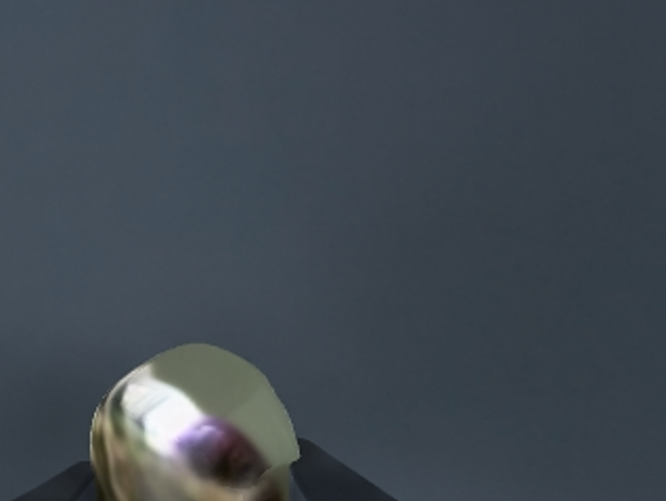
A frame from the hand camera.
- Please estimate how far the surface at (132, 451) lies from the surface at (55, 485). (Unit: cm) Leave out the unit.
= 0.8
- Along the viewing direction, how far away is the surface at (269, 447) in cm? Leave out the unit.
= 6.8
- How far does the surface at (55, 485) lie from the point of view of this shot in cm? Leave out the unit.
= 6.9
- Quick one: depth of the surface at (132, 451) in cm? Leave out the unit.
= 6.9
- What's the distance to the surface at (189, 445) from the camera position in cm? Leave out the unit.
= 6.6
